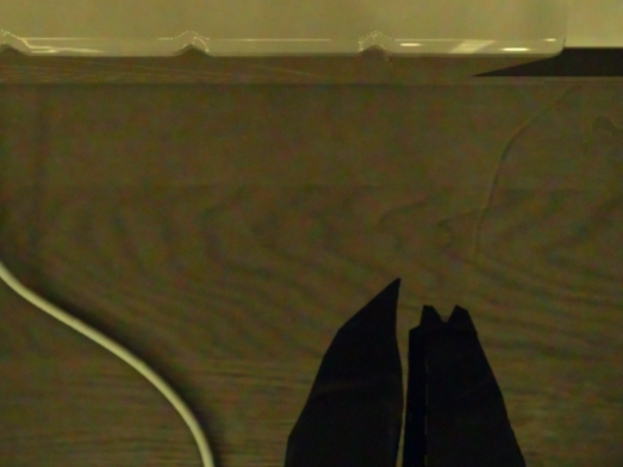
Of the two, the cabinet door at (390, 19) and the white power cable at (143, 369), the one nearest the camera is the cabinet door.
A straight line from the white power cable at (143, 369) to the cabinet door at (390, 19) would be 51 centimetres long.
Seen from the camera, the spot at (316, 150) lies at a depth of 52 centimetres.
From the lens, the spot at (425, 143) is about 51 centimetres away.
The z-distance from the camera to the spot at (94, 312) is 57 centimetres.
